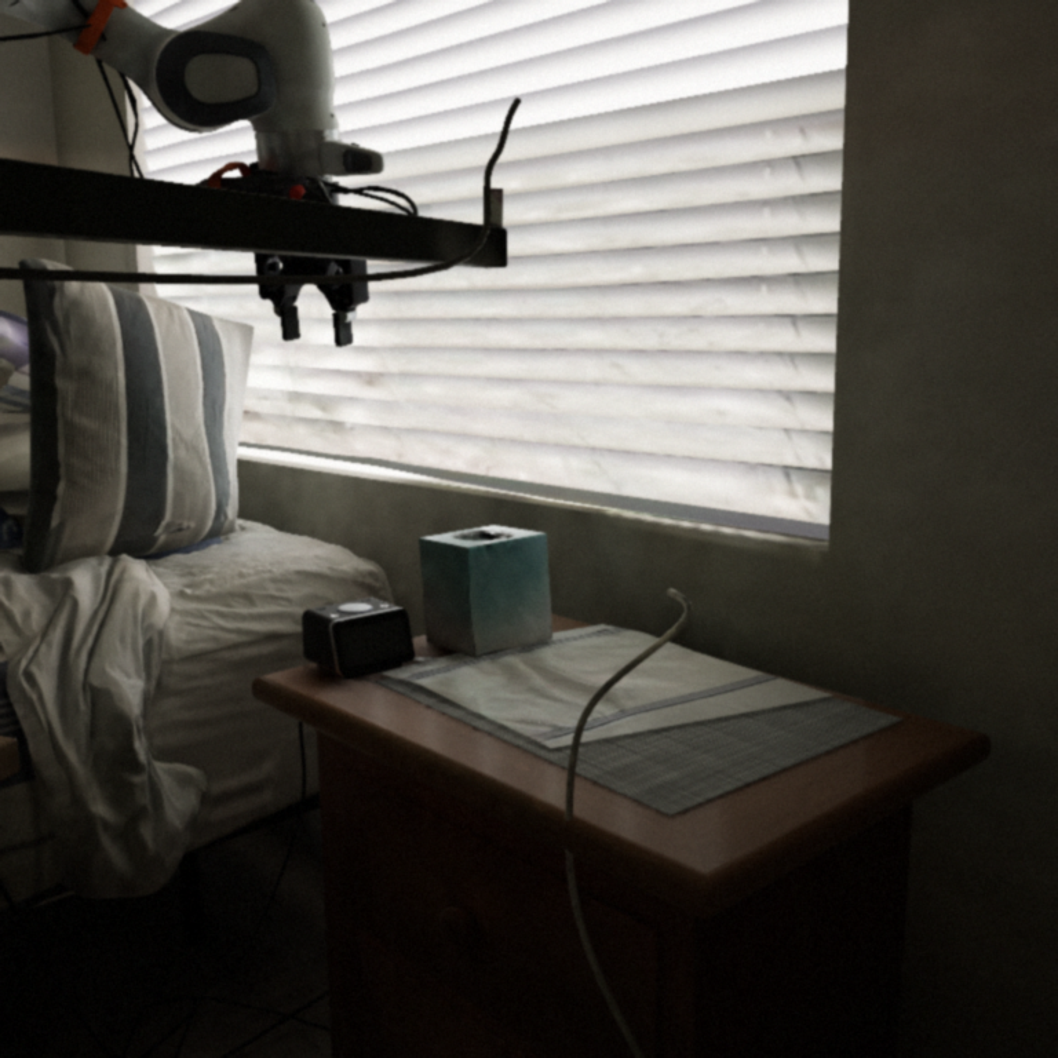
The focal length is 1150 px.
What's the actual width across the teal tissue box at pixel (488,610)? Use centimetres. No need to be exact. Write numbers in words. fifteen centimetres
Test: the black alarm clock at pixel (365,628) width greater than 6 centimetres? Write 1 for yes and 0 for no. 1
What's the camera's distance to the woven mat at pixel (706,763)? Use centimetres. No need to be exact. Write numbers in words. one hundred three centimetres
